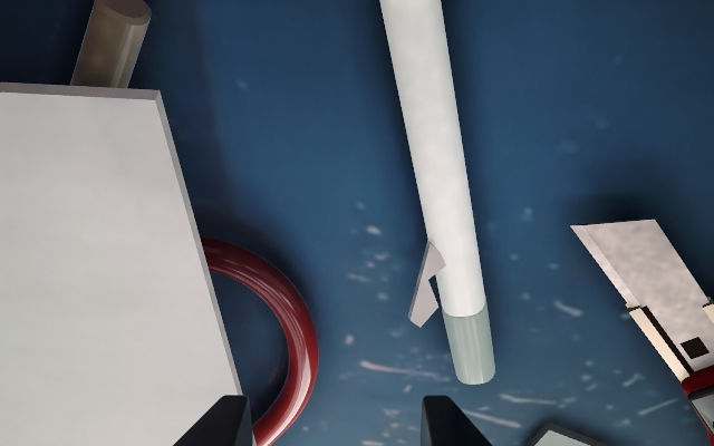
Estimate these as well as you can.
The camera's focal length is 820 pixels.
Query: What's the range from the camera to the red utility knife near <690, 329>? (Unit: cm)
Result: 20.8 cm.
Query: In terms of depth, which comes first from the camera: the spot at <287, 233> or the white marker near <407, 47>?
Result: The white marker near <407, 47>.
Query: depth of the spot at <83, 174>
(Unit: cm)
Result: 15.8 cm.
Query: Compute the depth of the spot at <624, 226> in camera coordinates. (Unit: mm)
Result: 190 mm.
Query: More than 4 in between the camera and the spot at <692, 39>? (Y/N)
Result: Y.
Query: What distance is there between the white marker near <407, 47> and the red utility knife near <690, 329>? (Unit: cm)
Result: 10.8 cm.
